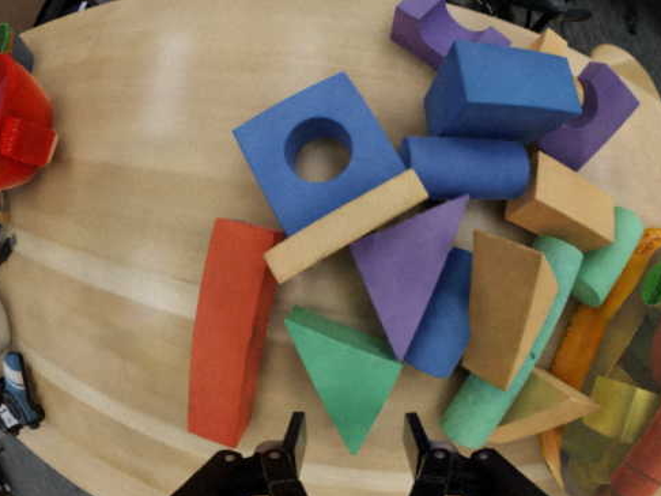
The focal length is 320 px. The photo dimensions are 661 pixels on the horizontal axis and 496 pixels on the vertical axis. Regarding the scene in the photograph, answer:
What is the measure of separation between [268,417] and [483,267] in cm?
18.7

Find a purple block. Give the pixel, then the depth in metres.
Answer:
[395,252], 0.166 metres

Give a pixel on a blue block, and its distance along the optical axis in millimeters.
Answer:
(335, 113), 166 millimeters

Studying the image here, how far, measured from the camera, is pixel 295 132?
0.175 m

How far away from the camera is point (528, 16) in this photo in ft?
1.155

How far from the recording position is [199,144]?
21.0cm

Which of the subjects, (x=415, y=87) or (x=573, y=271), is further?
(x=415, y=87)

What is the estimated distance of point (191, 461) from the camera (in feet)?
0.727

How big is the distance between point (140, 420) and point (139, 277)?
0.136 metres

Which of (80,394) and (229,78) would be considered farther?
(80,394)

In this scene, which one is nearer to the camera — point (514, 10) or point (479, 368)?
point (479, 368)

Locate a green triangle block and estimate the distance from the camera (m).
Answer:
(331, 358), 0.170 m

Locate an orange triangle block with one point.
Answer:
(522, 302)

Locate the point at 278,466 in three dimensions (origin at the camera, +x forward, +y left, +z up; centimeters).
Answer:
(10.5, 2.2, -8.8)

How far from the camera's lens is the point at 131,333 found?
21.9 cm

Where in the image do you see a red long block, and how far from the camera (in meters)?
(235, 264), 0.171 meters

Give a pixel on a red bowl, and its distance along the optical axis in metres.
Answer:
[8,139], 0.146 metres

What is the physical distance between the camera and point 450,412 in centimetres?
18.6

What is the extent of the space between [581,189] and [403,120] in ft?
0.435

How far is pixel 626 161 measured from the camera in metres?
0.189

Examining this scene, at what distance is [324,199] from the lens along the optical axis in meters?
0.168

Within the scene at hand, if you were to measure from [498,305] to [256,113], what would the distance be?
0.198m

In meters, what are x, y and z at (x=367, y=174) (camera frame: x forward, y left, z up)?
(0.166, -0.020, 0.040)
